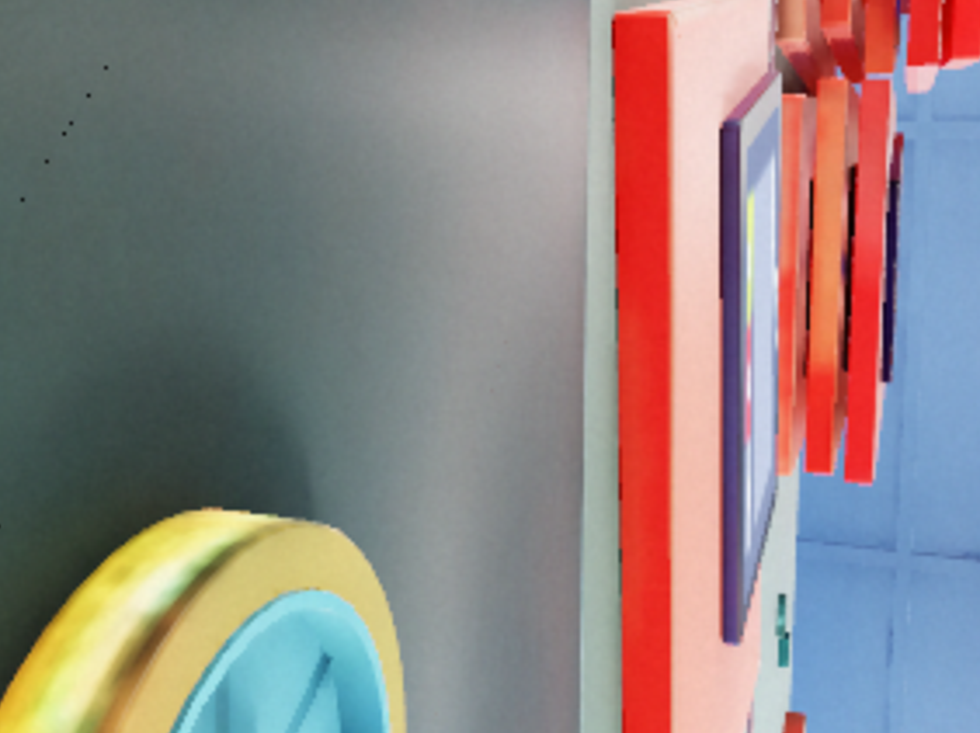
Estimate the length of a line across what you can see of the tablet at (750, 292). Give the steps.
True size: about 25.0 cm
Edge pixels: (750, 87), (750, 596)
Apparent size = 596 - 87 = 509 px
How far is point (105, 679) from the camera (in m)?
0.137
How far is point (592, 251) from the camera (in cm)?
39.1
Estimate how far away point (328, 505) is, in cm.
21.8
